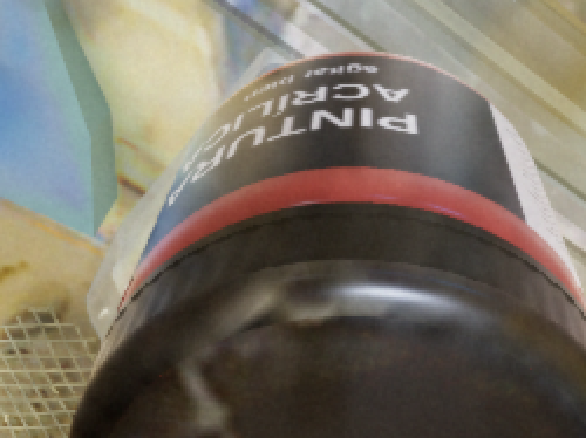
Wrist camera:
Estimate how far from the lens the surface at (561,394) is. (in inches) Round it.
4in.
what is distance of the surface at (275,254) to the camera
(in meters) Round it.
0.09m.
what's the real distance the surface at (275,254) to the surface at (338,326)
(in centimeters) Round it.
1cm.
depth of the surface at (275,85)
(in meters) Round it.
0.14m.
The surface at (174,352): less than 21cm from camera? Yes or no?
Yes.
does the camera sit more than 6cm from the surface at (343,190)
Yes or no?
Yes.
